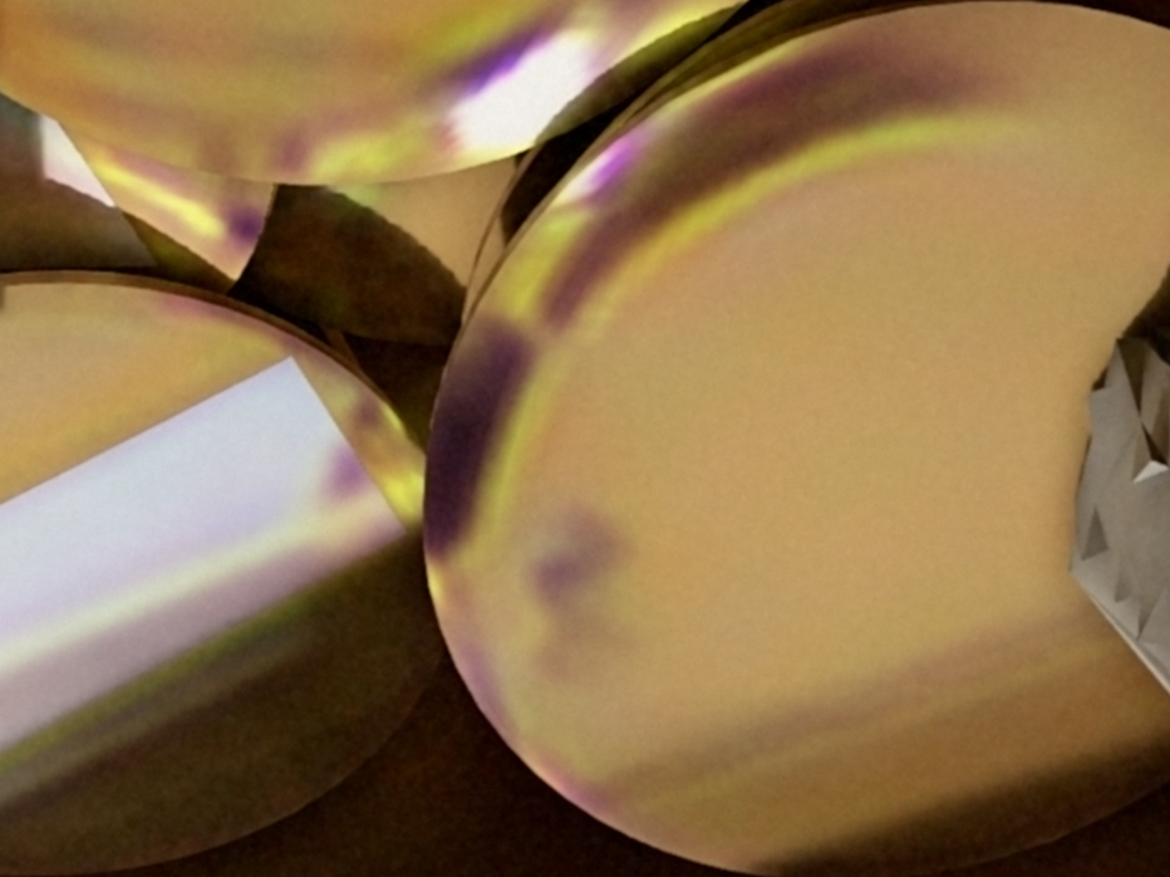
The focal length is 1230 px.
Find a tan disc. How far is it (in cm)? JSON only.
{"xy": [728, 326], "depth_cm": 6.6}
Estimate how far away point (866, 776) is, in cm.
7.9
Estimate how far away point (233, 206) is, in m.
0.078
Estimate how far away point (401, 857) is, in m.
0.117
